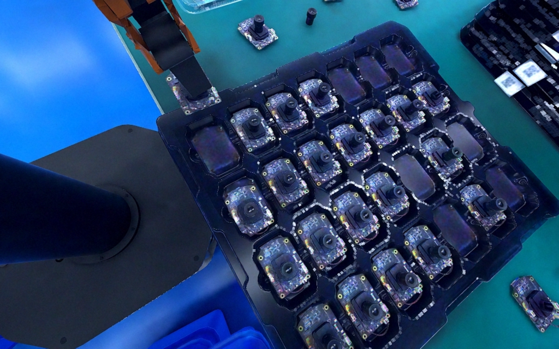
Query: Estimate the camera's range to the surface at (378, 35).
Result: 336 millimetres
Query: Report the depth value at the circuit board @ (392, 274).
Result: 242 millimetres
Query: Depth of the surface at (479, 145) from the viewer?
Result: 317 millimetres
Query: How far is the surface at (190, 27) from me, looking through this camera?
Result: 319 millimetres
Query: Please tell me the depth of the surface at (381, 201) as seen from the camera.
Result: 271 millimetres
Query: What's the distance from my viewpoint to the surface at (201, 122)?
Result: 264 millimetres
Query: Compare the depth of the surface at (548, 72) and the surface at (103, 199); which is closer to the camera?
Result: the surface at (548, 72)
